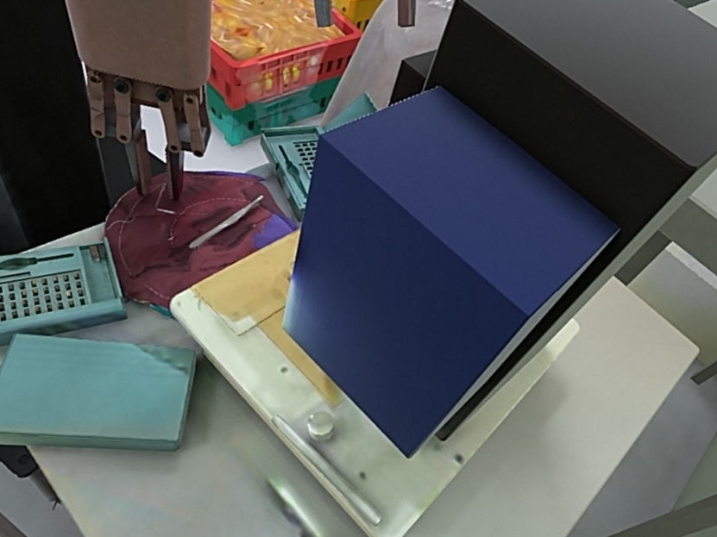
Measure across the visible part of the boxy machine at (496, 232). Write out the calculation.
Real size: about 12.3 cm
Edges: (363, 116), (582, 307)
Size in the image = sqrt((582 - 363)^2 + (307 - 116)^2) = 291 px
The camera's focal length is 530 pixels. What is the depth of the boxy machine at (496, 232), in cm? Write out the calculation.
Distance = focal length * real size / size in the image = 530 * 12.3 / 291 = 22.4 cm
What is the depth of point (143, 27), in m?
0.339
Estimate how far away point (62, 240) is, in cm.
44.0
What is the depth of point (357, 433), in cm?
34.6
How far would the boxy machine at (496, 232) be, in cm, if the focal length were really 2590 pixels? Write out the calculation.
Distance = focal length * real size / size in the image = 2590 * 12.3 / 291 = 109.5 cm
